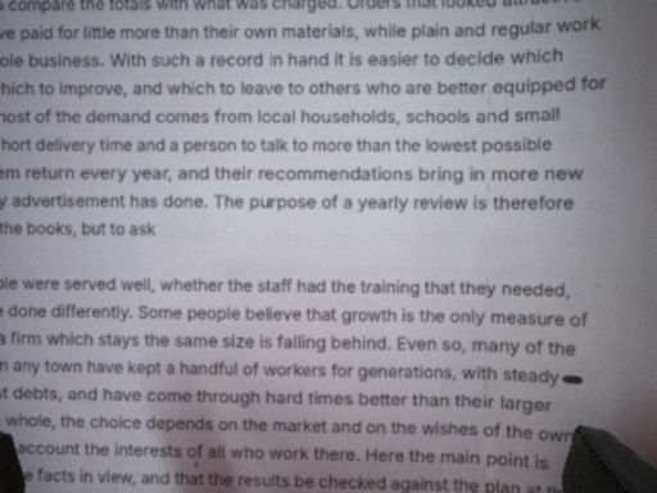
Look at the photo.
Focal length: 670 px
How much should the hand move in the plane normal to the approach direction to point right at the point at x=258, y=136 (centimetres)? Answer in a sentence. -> The sideways and vertical offset from the gripper's axis to the point at x=258, y=136 is 0.8 cm left and 3.0 cm up.
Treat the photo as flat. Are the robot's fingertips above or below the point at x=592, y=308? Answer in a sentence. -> In the photo, the robot's fingertips are below the point at x=592, y=308.
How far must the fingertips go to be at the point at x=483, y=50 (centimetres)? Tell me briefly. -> About 8.2 cm.
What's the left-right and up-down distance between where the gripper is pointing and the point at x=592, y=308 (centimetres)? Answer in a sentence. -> It needs 5.5 cm right and 0.5 cm up.
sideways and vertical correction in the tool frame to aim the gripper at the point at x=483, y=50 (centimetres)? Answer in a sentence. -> It's 3.5 cm right and 4.5 cm up in the gripper's frame.
